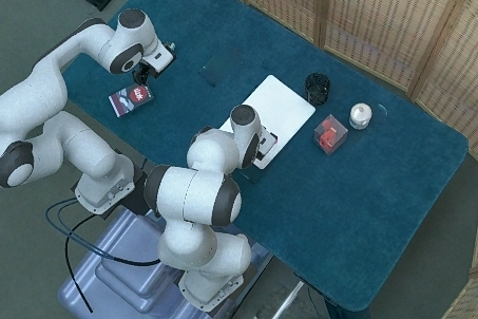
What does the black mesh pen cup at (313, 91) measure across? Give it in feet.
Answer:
0.3 feet.
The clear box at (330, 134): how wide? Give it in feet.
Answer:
0.4 feet.
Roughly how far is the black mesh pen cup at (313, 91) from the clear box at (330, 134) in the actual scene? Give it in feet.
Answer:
0.8 feet.
